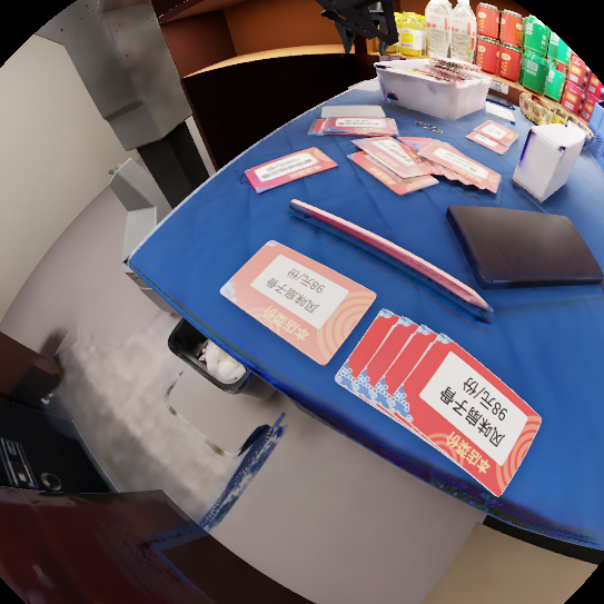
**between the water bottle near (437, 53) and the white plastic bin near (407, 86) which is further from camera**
Probably the water bottle.

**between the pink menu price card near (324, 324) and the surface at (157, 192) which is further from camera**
Probably the surface at (157, 192).

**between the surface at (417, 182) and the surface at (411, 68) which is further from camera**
Probably the surface at (411, 68).

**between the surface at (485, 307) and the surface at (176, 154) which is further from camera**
Probably the surface at (176, 154).

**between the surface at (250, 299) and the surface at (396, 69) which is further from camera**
Probably the surface at (396, 69).

